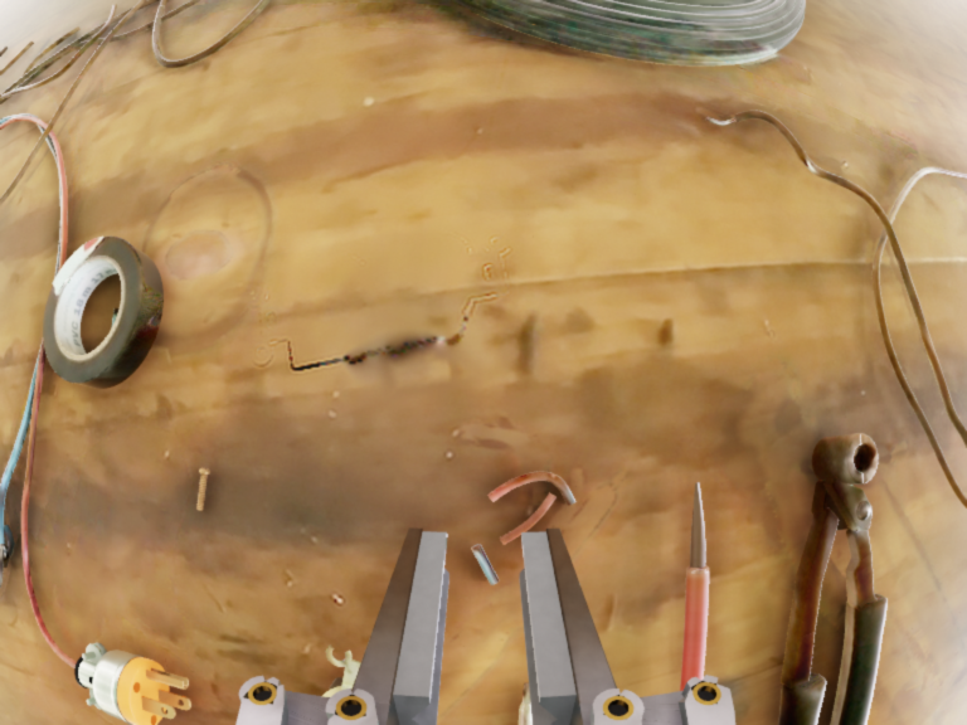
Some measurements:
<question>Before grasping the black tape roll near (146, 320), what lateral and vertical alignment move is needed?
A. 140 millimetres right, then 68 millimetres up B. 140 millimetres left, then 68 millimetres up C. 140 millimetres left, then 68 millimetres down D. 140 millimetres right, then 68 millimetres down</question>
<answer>B</answer>
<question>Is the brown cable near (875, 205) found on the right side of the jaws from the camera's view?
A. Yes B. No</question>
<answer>A</answer>
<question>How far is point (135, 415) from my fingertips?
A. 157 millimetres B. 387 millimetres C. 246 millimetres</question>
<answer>A</answer>
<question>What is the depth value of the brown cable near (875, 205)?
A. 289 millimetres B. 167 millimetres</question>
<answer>B</answer>
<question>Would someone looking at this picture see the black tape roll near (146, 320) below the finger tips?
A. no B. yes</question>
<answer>A</answer>
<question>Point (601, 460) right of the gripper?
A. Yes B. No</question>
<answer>A</answer>
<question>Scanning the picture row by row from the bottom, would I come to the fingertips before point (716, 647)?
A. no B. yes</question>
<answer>A</answer>
